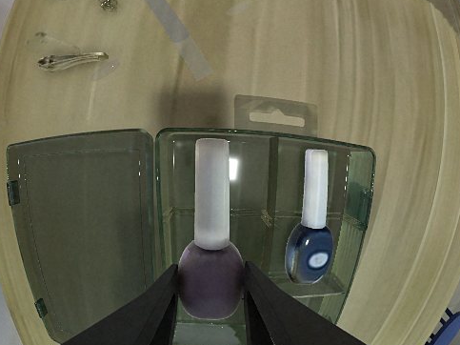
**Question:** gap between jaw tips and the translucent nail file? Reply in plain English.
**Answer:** 14.2 centimetres away.

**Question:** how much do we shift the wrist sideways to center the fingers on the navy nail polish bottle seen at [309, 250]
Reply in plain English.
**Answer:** About 6.1 centimetres to the right.

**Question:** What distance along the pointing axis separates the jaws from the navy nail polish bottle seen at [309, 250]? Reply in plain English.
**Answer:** 2.1 centimetres ahead.

